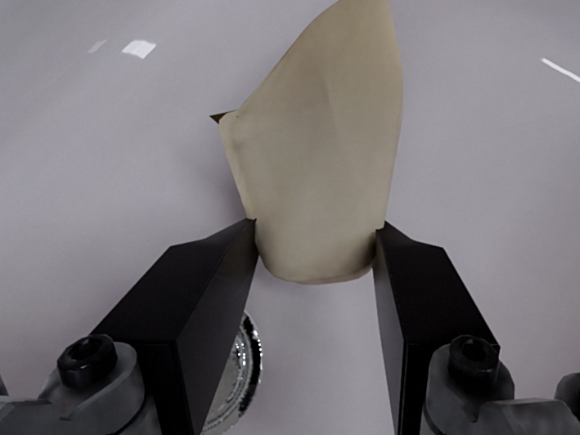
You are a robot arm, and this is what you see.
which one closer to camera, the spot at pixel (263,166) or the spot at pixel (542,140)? The spot at pixel (263,166), by the look of it.
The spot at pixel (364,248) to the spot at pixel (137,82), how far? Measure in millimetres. Approximately 173 mm.
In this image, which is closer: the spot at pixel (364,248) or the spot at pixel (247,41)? The spot at pixel (364,248) is in front.
